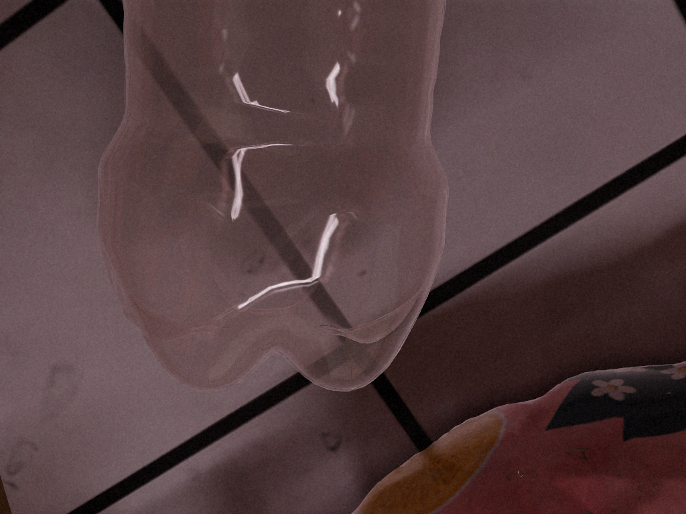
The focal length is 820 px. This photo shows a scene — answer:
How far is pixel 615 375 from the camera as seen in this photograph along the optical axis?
0.17 m

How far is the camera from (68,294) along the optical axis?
190mm

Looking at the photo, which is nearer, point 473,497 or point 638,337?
point 473,497

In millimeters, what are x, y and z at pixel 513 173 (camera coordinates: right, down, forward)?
(38, -18, 182)

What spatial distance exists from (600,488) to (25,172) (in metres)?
0.14

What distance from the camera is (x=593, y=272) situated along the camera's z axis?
7.39 inches

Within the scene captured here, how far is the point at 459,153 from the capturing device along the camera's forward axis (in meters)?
0.18

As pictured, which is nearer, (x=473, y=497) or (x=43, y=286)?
(x=473, y=497)

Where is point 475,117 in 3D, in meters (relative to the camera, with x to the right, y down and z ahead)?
(0.029, -0.030, 0.178)

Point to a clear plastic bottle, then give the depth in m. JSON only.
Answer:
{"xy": [248, 185], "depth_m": 0.119}

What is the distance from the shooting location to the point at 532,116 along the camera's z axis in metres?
0.18

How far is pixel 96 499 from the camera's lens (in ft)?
0.67

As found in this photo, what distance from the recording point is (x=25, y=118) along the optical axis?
178 millimetres

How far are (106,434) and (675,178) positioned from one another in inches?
5.72

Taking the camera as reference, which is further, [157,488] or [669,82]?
[157,488]

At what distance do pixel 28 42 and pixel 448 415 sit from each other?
0.13m

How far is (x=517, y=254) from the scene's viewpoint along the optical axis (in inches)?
7.35

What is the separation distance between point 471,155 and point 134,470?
112 millimetres
